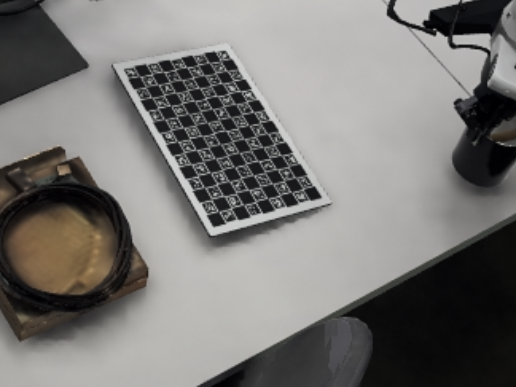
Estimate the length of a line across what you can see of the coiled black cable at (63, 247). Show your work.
Actual size ≈ 17.3 cm
Endpoints: (14, 198), (112, 296)
Size in pixels = sqrt((112 - 14)^2 + (296 - 198)^2) = 139 px
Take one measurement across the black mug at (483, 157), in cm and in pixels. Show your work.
Actual size ≈ 8.9 cm
Endpoints: (452, 153), (515, 162)
Size in pixels = sqrt((515 - 452)^2 + (162 - 153)^2) = 64 px
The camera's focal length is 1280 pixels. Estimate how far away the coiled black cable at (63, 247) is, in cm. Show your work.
Depth = focal length * actual size / size in pixels = 1280 * 17.3 / 139 = 159.3 cm
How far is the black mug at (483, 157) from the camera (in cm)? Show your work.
Depth = focal length * actual size / size in pixels = 1280 * 8.9 / 64 = 178.0 cm
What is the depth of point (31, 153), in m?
1.69
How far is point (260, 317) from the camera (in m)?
1.60
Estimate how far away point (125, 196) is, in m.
1.68
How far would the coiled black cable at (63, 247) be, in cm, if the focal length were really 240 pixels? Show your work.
Depth = focal length * actual size / size in pixels = 240 * 17.3 / 139 = 29.9 cm
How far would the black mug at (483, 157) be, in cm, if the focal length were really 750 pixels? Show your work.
Depth = focal length * actual size / size in pixels = 750 * 8.9 / 64 = 104.3 cm
